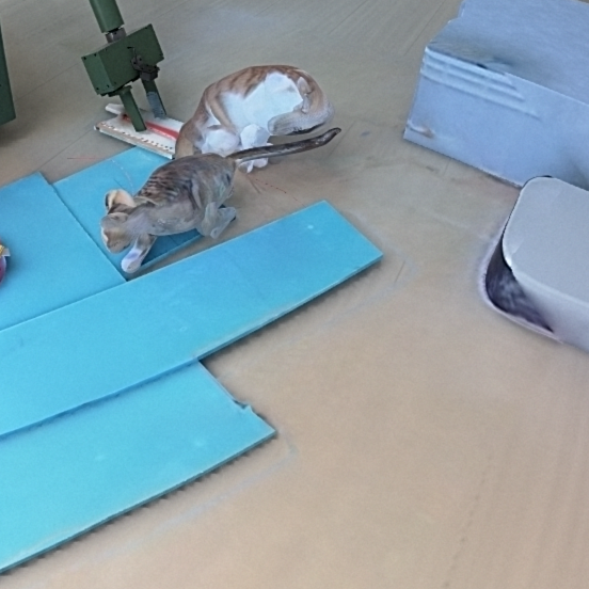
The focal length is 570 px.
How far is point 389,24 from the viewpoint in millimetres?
1393

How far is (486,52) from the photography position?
896mm

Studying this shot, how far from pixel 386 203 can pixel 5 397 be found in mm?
642

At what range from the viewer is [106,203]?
68.7cm

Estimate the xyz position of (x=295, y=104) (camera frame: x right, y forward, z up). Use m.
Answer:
(0.001, 0.825, 0.284)

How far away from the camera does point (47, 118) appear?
97.3 centimetres

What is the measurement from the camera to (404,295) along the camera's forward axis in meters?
0.807

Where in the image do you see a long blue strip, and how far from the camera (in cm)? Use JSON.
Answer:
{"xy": [179, 333], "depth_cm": 69.1}

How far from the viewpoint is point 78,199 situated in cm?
84.0

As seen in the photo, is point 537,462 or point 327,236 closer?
point 537,462

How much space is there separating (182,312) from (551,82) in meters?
0.694

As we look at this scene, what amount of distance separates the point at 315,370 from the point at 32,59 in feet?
3.077

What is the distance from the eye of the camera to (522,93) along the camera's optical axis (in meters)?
0.865

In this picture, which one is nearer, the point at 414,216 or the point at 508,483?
the point at 508,483

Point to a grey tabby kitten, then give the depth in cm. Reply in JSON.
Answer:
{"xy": [193, 187], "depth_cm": 75.0}

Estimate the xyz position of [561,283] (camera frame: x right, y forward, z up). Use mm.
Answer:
(362, 731, 0)

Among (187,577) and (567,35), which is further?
(567,35)

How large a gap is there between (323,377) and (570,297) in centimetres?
34.3

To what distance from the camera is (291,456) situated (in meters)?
0.640
